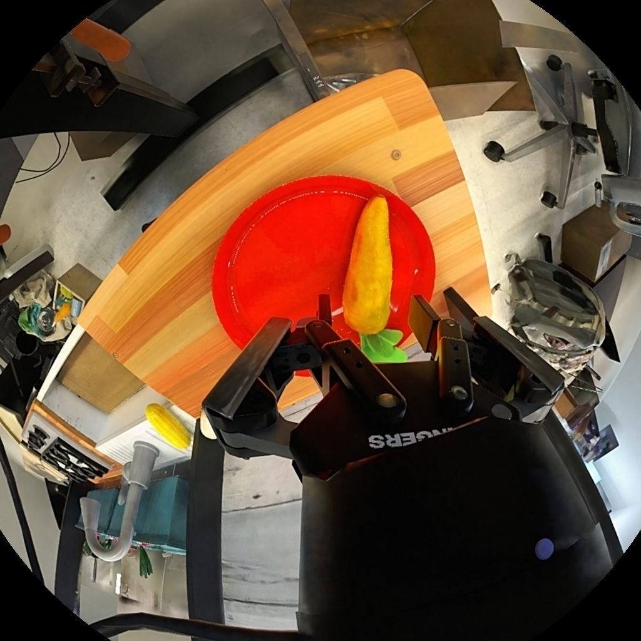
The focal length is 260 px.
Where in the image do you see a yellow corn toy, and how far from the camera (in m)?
(171, 424), 0.280 m

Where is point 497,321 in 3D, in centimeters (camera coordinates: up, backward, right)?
(-0.5, -110.8, 87.8)

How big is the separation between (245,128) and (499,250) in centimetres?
100.6

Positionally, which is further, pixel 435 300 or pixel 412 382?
pixel 435 300

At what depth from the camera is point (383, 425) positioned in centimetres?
7.4

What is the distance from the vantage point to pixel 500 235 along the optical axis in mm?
838

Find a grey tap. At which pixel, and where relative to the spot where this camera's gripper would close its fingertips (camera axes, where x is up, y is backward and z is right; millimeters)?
(133, 497), offset (-279, -91, -315)

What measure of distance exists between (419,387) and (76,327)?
34.9cm

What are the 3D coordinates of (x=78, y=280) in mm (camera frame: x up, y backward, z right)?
(136, -618, -817)

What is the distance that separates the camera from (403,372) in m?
0.094

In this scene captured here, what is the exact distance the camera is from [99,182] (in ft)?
1.726

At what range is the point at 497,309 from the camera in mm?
1062

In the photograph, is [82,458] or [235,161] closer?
[235,161]

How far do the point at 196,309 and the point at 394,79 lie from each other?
24.7 cm

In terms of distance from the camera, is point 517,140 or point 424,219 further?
point 517,140

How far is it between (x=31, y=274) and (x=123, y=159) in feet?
1.857

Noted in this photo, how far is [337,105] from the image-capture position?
0.456 feet

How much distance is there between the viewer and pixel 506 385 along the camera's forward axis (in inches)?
4.06

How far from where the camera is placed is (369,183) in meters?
0.156

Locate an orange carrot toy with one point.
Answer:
(369, 308)
